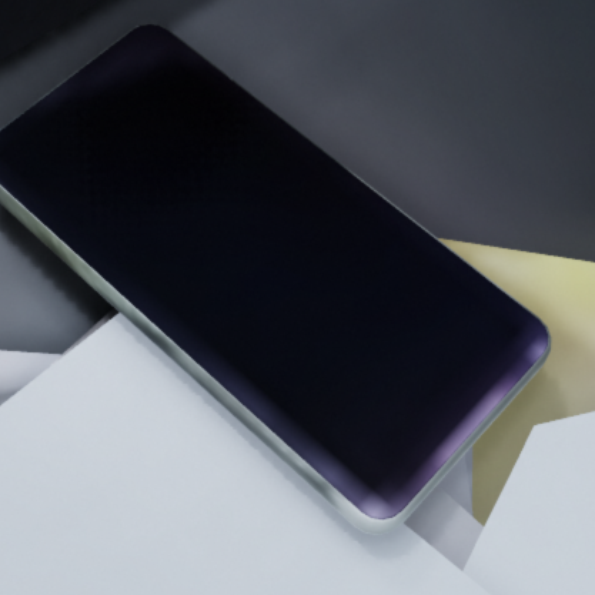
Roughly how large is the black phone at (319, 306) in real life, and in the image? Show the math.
Actual size ≈ 16.3 cm
Edge pixels: (68, 77), (472, 445)
Size in the image = √((472 − 68)² + (445 − 77)²) = 546 px
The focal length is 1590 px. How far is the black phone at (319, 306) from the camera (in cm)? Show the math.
Depth = focal length × actual size ÷ size in the image = 1590 × 16.3 ÷ 546 = 47.5 cm
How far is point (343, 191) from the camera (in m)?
0.476
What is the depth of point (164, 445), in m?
0.441
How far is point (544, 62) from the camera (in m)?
0.522
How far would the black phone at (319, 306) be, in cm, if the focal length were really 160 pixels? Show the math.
Depth = focal length × actual size ÷ size in the image = 160 × 16.3 ÷ 546 = 4.8 cm
